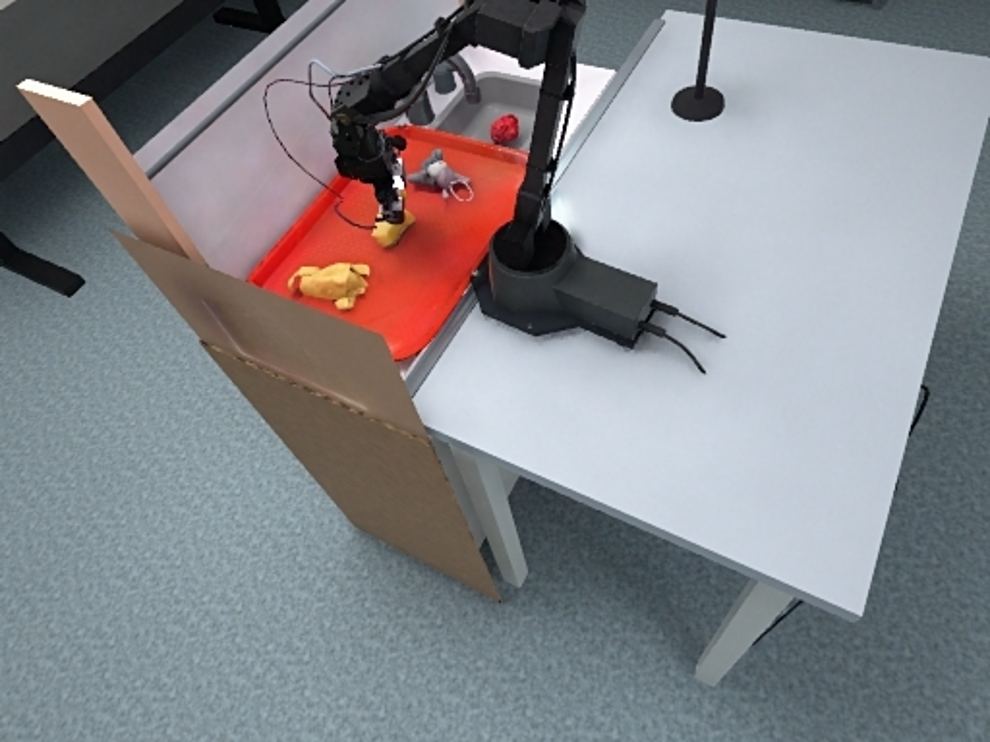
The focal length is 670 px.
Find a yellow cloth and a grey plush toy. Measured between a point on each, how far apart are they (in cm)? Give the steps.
Yellow cloth: pixel (335, 285), depth ≈ 88.3 cm
Grey plush toy: pixel (441, 178), depth ≈ 97.4 cm
Difference in the image plane ≈ 21.3 cm
Depth difference = 97.4 − 88.3 = 9.1 cm
Distance = √(difference in the image plane² + depth difference²) = √(21.3² + 9.1²) = 23.2 cm
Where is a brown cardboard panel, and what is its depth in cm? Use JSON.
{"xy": [385, 493], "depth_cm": 110.7}
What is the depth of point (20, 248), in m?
2.23
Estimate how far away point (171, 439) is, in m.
1.73
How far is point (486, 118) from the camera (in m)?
1.19
